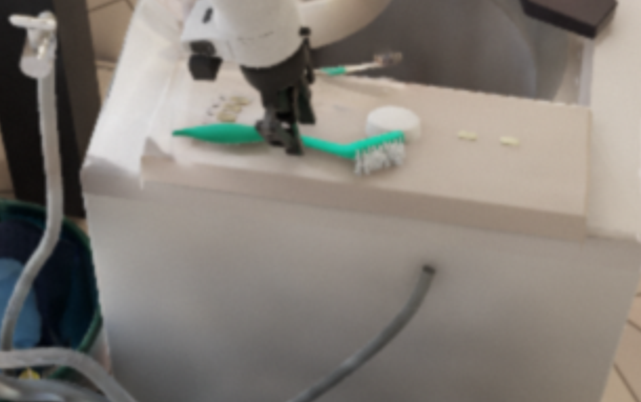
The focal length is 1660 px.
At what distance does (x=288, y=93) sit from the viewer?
1.82 meters

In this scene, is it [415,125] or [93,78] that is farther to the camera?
[93,78]

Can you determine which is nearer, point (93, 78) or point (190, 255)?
point (190, 255)

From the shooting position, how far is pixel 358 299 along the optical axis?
2.08 meters

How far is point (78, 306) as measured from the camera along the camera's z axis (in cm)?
250.1

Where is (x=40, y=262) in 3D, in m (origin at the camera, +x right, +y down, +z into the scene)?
(-0.352, 0.077, 2.078)

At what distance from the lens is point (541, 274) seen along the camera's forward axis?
1972mm

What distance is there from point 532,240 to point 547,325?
0.589 ft

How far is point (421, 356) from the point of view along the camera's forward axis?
2169 millimetres

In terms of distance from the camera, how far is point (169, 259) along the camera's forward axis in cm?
207.6

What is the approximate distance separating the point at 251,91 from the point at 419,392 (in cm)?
50.8

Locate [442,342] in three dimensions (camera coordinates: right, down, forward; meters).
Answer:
(0.156, 0.180, 2.131)

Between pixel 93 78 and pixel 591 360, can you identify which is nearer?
pixel 591 360

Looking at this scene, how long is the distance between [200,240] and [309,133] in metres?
0.21

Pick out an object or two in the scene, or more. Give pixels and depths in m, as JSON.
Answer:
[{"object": "dark dust box", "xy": [583, 7], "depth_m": 2.096}, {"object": "green scrub brush", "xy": [396, 148], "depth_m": 1.886}]

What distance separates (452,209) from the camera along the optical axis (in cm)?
189.3

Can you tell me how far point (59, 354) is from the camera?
7.106ft

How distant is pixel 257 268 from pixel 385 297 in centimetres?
16.4
